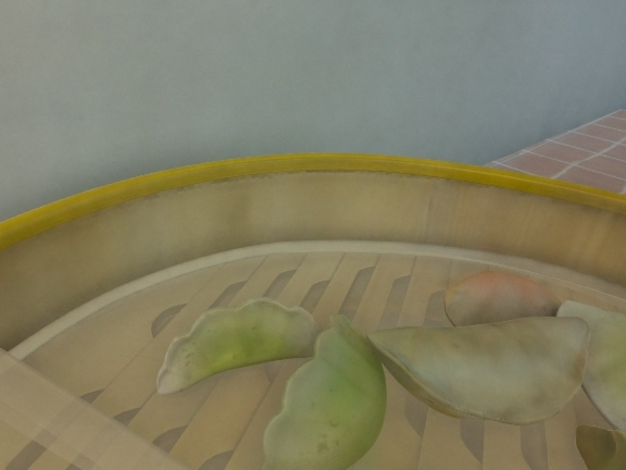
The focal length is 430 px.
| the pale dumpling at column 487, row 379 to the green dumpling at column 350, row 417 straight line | 1.3 inches |
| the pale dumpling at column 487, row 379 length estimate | 1.8 inches |
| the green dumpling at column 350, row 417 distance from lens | 3.6 inches |
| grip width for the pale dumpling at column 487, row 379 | 0.9 inches |
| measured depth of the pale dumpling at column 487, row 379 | 3.9 inches |
